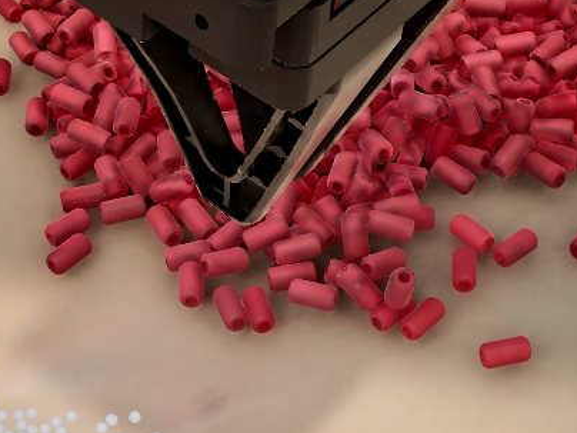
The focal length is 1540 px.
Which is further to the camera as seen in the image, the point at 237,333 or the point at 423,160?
the point at 423,160

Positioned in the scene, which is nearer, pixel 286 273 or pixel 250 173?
pixel 250 173

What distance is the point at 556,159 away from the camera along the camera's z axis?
1.230 feet

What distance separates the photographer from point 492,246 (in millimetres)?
359

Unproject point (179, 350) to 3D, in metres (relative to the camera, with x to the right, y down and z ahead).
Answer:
(-0.024, 0.030, 0.340)

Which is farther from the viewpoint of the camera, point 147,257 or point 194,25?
point 147,257

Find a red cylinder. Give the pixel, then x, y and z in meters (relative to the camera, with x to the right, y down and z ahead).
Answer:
(122, 126), at (-0.040, -0.022, 0.376)

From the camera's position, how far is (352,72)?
0.791 feet

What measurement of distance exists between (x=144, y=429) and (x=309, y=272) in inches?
2.10

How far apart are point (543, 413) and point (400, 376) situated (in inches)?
1.24

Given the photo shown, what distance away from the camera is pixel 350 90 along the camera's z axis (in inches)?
9.95

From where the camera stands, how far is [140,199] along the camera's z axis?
0.37 m

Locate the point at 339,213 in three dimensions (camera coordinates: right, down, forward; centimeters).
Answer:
(1.2, -0.1, 35.9)

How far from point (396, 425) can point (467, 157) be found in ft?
0.26

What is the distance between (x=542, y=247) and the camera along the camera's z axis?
1.181ft

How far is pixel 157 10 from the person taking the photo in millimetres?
216

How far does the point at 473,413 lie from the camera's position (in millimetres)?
325

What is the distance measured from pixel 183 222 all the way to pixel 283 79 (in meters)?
0.15
